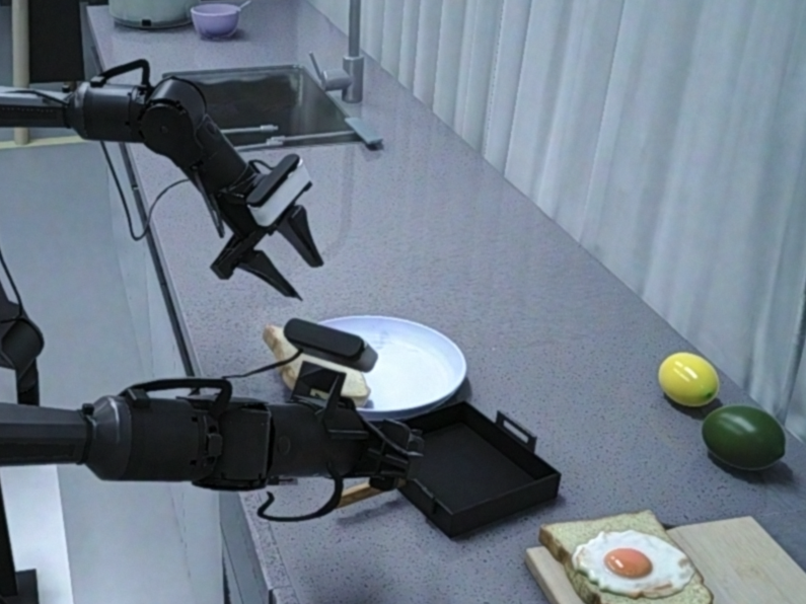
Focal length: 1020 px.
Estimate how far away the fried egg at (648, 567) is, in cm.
84.9
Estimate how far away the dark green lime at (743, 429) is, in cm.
105.2
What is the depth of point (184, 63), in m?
2.420
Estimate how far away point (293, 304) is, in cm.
139.9
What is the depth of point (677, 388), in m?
1.157
